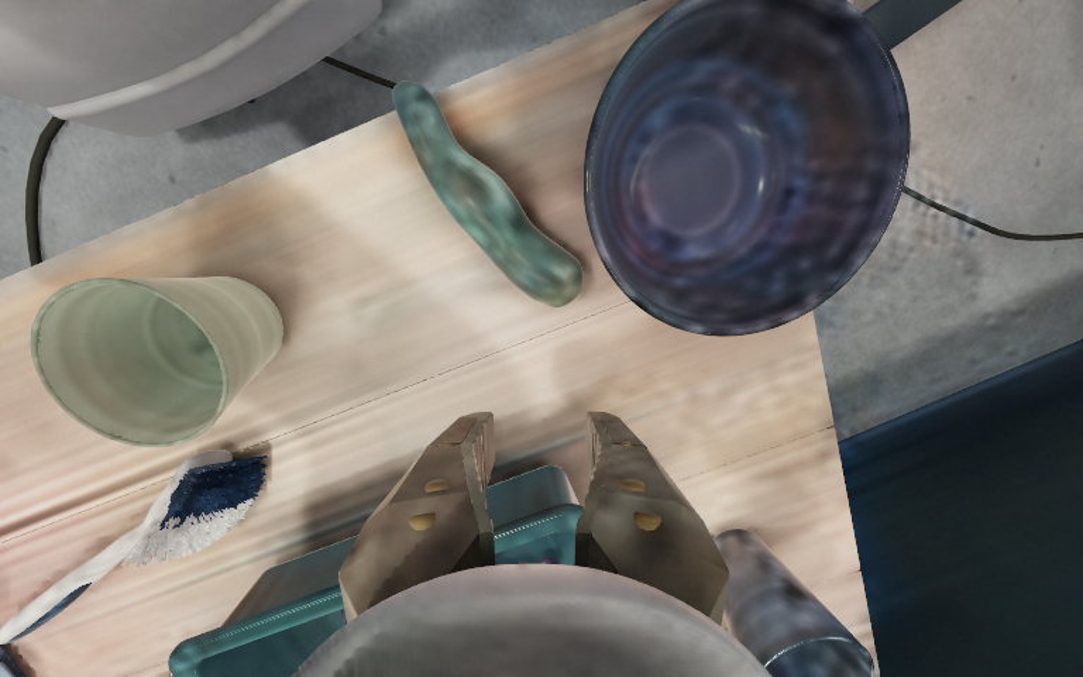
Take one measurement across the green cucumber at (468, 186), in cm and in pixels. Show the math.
Actual span: about 14.2 cm
Opposite edges: (392, 99), (570, 302)
Span in pixels = sqrt((570 - 392)^2 + (302 - 99)^2) = 270 px
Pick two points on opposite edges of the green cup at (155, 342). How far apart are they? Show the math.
Actual span: about 8.3 cm
Opposite edges: (155, 279), (157, 447)
Span in pixels = sqrt((157 - 155)^2 + (447 - 279)^2) = 168 px
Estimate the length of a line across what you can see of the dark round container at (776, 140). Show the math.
Actual span: about 14.5 cm
Opposite edges: (583, 168), (906, 168)
Span in pixels = 906 - 583 = 323 px
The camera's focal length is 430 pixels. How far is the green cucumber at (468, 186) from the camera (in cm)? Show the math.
Depth = focal length * actual span / span in pixels = 430 * 14.2 / 270 = 22.6 cm
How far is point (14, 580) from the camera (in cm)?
32.4
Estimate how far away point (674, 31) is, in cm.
18.6
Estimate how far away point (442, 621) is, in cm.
6.7
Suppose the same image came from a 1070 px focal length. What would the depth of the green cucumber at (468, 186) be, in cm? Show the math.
Depth = focal length * actual span / span in pixels = 1070 * 14.2 / 270 = 56.3 cm
